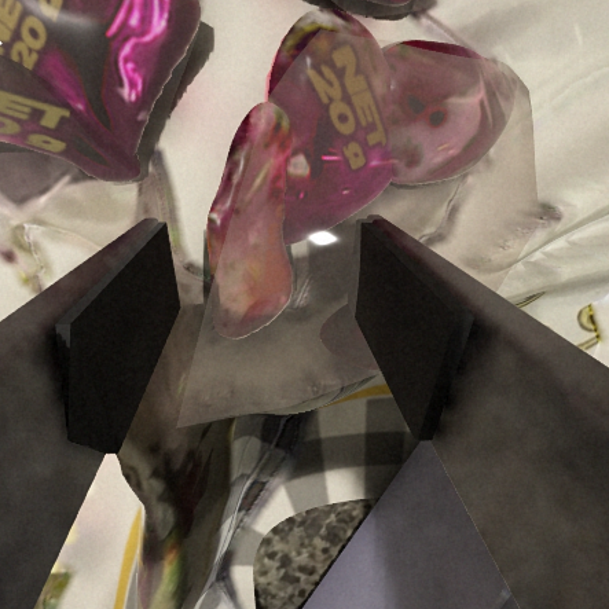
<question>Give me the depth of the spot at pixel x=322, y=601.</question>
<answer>roughly 0.158 m</answer>
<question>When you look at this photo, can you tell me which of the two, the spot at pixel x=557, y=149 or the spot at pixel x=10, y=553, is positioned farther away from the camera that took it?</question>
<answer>the spot at pixel x=557, y=149</answer>
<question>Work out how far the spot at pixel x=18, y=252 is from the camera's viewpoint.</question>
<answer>roughly 0.112 m</answer>
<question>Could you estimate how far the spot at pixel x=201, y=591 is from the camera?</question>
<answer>roughly 0.142 m</answer>
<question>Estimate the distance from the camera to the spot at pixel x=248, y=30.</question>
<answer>roughly 0.115 m</answer>
